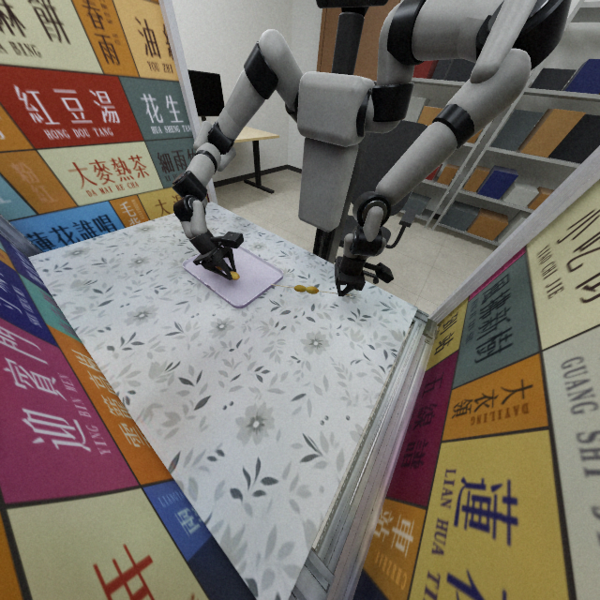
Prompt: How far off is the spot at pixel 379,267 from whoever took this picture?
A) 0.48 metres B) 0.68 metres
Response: A

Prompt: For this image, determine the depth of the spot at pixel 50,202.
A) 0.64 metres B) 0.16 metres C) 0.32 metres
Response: A

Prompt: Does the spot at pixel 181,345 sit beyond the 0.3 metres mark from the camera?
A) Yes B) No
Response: A

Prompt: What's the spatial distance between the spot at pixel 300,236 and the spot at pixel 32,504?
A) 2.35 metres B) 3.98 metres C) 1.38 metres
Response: A

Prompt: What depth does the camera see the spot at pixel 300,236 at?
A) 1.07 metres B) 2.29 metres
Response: B

